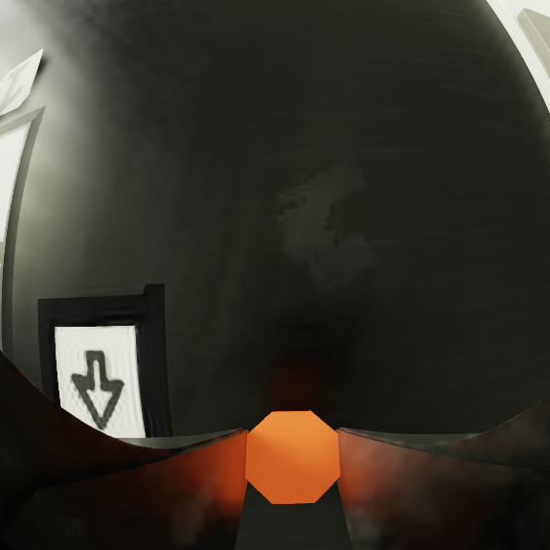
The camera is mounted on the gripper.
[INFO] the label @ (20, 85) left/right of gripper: left
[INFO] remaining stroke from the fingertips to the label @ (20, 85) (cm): 13
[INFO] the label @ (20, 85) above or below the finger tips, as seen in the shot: above
